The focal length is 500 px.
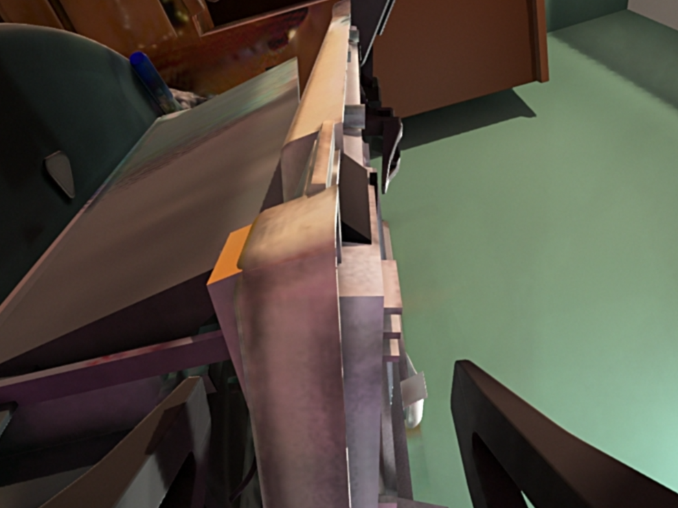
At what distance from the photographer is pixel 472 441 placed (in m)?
0.10

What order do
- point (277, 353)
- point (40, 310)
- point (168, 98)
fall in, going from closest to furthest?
point (277, 353) → point (40, 310) → point (168, 98)

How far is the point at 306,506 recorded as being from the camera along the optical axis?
98 mm

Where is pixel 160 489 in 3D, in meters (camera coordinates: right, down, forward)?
(-0.028, 0.037, 0.077)

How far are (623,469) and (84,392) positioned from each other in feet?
0.46

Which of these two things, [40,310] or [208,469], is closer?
[208,469]

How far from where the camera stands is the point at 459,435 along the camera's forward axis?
0.11m

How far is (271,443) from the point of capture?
8.9cm

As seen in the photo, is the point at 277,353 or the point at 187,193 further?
the point at 187,193

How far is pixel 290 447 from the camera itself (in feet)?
0.29

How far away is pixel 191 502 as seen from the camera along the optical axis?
9.3 cm

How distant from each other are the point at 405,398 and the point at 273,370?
207mm

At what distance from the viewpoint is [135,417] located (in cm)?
15.6

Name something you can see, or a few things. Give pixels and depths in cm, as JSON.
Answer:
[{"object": "small grey pick", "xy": [55, 170], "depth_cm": 27.5}, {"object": "screwdriver", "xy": [148, 74], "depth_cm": 42.9}]

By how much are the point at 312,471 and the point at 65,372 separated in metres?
0.09

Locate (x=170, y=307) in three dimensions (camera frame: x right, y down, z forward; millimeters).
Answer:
(-52, 16, 154)

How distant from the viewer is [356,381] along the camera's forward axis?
0.300 ft
